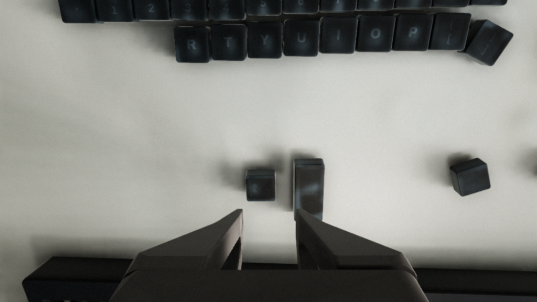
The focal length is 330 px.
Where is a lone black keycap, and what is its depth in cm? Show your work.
Position in the image: (465, 171)
Opposite edges: (465, 161), (475, 192)
Apparent span = sqrt((475 - 465)^2 + (192 - 161)^2) = 33 px
Actual span: about 1.7 cm
Depth = focal length * actual span / apparent span = 330 * 1.7 / 33 = 17.0 cm
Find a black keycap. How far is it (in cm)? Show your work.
Position in the image: (266, 191)
Opposite edges: (260, 169), (260, 201)
Apparent span = 201 - 169 = 32 px
Actual span: about 1.7 cm
Depth = focal length * actual span / apparent span = 330 * 1.7 / 32 = 17.5 cm
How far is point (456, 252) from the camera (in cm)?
19.9
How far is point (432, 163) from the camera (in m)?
0.178
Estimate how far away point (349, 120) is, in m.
0.170
